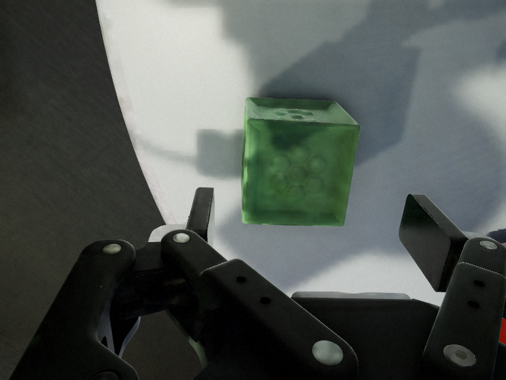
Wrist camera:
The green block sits 3 centimeters from the gripper's fingertips.
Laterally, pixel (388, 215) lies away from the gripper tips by 7 centimeters right.
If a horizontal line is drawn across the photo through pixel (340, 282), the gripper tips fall above it.
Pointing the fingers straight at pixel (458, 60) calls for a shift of 10 centimeters right and 5 centimeters up.
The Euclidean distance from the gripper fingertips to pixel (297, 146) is 3 centimeters.
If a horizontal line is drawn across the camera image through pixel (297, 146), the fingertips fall below it.
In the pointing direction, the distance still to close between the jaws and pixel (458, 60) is 8 centimeters.
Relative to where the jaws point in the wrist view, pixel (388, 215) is 5 centimeters down.
